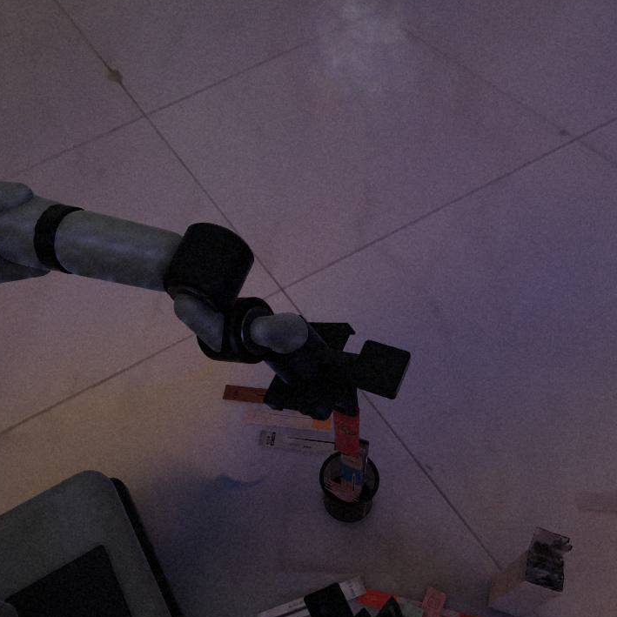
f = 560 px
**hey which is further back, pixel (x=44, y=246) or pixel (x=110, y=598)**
pixel (x=110, y=598)

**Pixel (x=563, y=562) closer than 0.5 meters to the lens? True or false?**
false

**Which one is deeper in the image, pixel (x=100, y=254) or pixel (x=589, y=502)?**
pixel (x=589, y=502)

